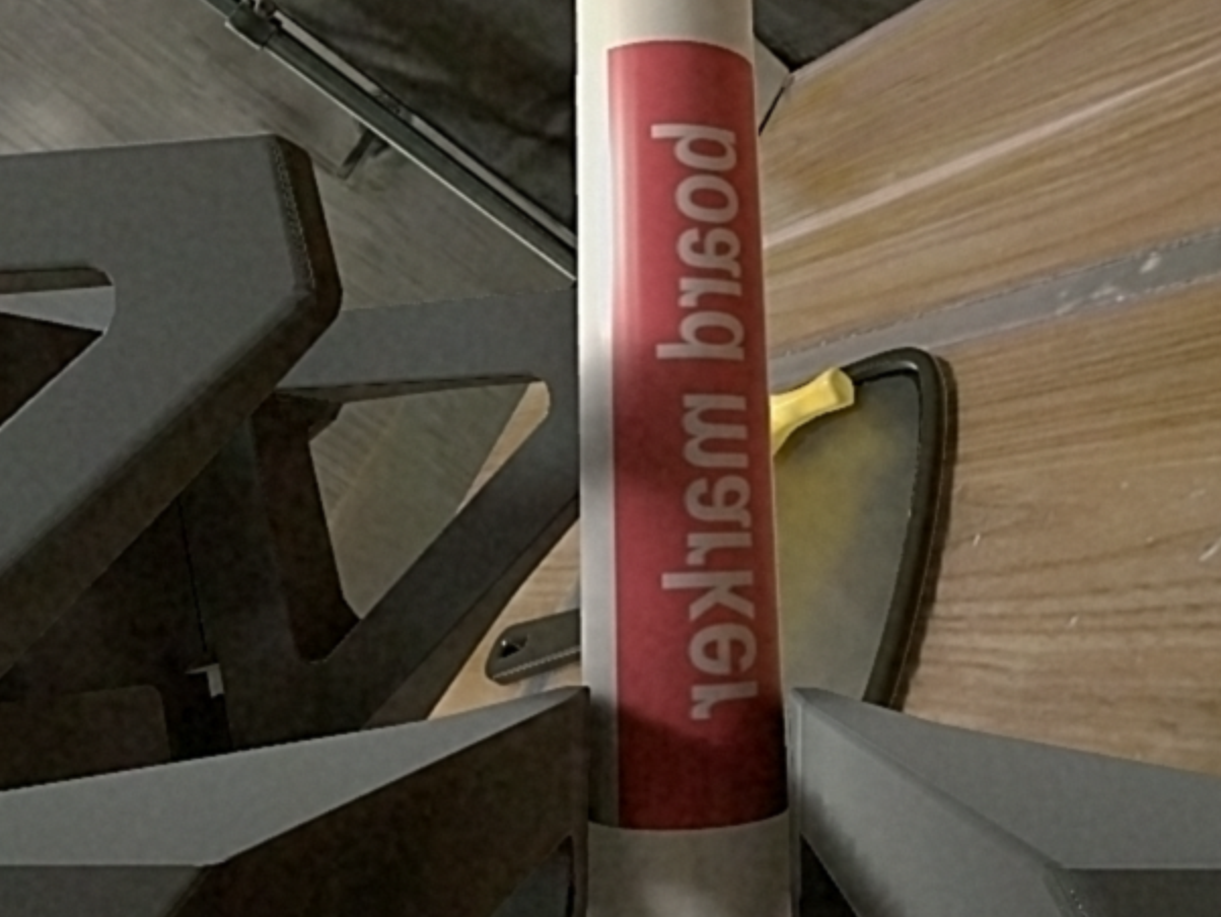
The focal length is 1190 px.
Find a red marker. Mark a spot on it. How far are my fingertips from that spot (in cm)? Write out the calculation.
Where the fingertips would meet: pixel (690, 759), depth ≈ 10.7 cm
Red marker: pixel (684, 546), depth ≈ 10.2 cm
Forward = object depth - fingertip depth = 10.2 - 10.7 = -0.5 cm
Right of the fingertips ≈ 0.0 cm
Down from the fingertips ≈ -2.0 cm
Distance = √(forward² + right² + down²) = √((-0.5)² + 0.0² + (-2.0)²) = 2.1 cm
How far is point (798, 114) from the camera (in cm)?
73.1
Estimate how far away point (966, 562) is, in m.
0.367
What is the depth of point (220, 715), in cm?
17.0
